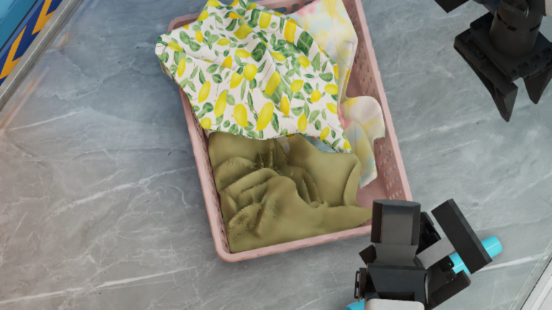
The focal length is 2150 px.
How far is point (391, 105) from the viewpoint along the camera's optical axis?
288.7 centimetres

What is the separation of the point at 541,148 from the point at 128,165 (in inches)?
21.76

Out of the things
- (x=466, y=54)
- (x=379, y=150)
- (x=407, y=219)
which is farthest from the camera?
(x=379, y=150)

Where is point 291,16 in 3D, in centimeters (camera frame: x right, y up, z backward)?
(2.0, 18.3, -283.0)

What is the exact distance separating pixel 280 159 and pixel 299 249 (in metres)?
0.122

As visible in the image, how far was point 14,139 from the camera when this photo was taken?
2.857 meters

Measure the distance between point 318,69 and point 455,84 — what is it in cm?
21.9

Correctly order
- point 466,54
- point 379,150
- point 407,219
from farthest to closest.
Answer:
point 379,150 > point 466,54 > point 407,219

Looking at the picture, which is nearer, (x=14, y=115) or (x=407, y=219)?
(x=407, y=219)

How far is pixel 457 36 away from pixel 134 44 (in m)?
0.479

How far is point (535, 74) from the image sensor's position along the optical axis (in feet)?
8.711

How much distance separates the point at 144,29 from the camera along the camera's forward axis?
2915 millimetres

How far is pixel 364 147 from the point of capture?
281.1 cm

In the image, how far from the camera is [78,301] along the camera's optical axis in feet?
9.140

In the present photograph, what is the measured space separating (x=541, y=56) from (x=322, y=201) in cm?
34.8

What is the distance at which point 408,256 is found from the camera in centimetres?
250.0

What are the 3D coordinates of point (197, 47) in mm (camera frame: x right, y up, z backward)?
(-101, 139, -2759)

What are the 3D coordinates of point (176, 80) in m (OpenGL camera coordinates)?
(-0.128, 0.096, -2.756)

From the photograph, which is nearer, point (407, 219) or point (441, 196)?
point (407, 219)

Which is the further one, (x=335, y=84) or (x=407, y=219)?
(x=335, y=84)

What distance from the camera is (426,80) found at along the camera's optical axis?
290.0cm

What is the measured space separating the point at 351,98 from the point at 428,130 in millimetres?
128

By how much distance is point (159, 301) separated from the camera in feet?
9.149
